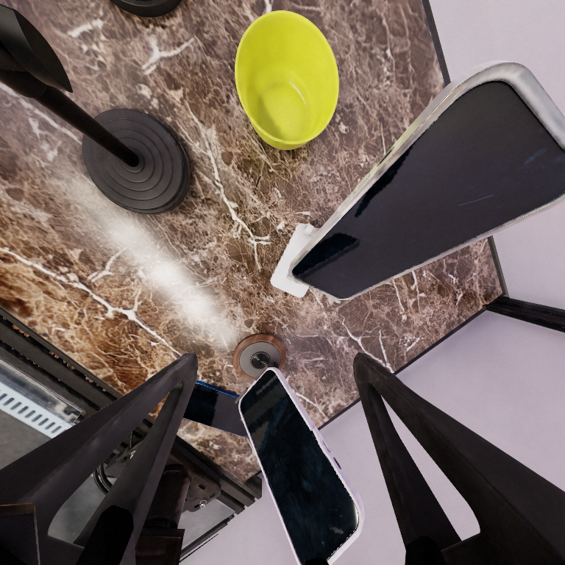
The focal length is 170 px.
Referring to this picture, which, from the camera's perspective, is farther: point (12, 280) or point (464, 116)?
point (12, 280)

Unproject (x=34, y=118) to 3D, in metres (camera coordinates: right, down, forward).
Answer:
(-0.285, -0.189, 0.191)

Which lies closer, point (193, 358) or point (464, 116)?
point (464, 116)

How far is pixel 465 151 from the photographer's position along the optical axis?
69 millimetres

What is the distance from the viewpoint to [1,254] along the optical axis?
0.701 feet

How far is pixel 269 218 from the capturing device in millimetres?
254

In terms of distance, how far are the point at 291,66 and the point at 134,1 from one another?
0.174 m

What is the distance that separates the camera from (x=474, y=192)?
8.0 cm

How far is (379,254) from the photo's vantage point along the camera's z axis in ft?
0.403

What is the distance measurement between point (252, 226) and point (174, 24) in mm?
235

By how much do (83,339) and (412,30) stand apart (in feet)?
2.120

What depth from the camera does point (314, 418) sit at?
35.7 centimetres

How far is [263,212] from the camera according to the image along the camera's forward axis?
251 mm

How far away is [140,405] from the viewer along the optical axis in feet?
0.200

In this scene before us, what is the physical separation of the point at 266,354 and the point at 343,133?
0.367 m

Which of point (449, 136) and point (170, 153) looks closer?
point (449, 136)

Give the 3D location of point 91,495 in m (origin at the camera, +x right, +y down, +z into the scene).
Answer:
(-0.356, 0.397, 0.310)
